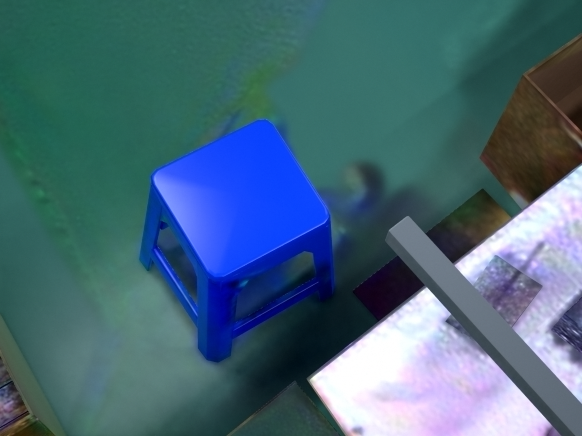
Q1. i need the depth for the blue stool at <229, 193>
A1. 2.12 m

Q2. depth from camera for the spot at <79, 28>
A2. 2.81 m

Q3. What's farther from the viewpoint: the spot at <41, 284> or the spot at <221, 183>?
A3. The spot at <41, 284>

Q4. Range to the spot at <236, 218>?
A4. 2.11 m

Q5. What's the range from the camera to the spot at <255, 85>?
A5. 2.77 m

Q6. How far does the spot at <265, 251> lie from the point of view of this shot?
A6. 2.09 m

